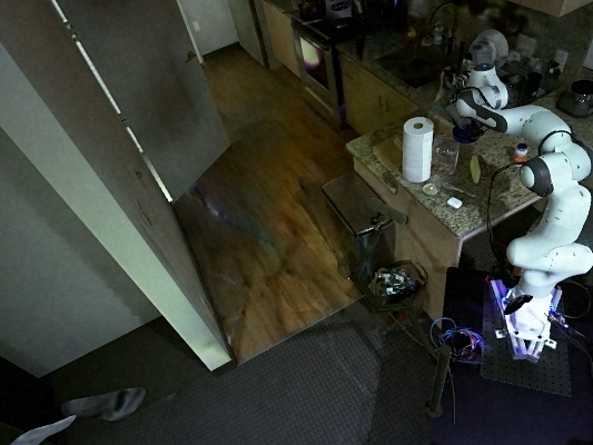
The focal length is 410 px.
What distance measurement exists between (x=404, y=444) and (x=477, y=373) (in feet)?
2.594

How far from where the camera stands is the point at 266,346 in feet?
8.550

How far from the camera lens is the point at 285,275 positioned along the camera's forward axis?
294.1cm

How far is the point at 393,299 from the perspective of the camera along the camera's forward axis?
2.298 metres

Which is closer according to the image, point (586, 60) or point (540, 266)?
point (540, 266)

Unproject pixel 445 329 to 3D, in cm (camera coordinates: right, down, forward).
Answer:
(62.1, 44.7, 170.7)

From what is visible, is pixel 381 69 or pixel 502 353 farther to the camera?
pixel 381 69

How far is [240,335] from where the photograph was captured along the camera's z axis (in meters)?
2.690

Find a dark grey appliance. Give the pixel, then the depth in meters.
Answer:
(579, 106), 2.020 meters

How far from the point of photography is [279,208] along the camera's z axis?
339.2cm

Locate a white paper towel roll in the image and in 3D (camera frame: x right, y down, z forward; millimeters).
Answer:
[413, 140], at (512, -357, 1796)

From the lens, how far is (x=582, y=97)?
2011 mm

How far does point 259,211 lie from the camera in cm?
340.9

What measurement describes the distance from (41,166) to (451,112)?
1.480 m

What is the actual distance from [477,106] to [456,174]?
23.25 inches

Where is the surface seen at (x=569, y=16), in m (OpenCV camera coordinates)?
(1.400, -1.059, 2.101)

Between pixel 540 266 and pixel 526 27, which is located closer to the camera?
pixel 540 266

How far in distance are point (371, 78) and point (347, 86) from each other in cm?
43.9

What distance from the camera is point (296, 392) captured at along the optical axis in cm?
238.4
